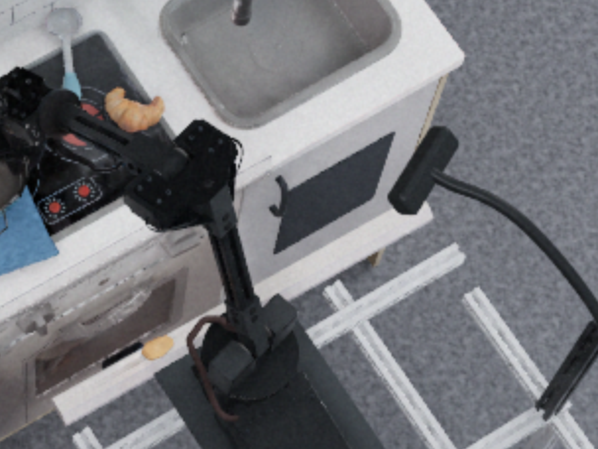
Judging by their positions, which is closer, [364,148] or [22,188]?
[22,188]

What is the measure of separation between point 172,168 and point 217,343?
0.947 ft

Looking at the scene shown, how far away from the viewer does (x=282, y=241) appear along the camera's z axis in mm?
2668

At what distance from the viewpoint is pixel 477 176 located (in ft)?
10.212

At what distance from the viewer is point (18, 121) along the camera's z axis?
2087 millimetres

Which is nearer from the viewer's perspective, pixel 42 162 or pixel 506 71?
pixel 42 162

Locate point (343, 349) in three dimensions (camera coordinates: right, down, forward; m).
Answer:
(0.060, 0.170, 2.994)

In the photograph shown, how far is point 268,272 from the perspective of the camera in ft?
9.054

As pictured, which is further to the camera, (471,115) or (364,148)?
(471,115)

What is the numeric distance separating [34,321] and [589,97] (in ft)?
3.710

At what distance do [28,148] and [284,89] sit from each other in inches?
14.35

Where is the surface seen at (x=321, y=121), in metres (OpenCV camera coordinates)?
(0.025, -0.114, 2.411)

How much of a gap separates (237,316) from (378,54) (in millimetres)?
461

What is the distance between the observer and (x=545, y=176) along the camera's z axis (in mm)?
3123

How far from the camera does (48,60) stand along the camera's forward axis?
2.402 metres

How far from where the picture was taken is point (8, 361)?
243.7cm

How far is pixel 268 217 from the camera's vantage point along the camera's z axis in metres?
2.563
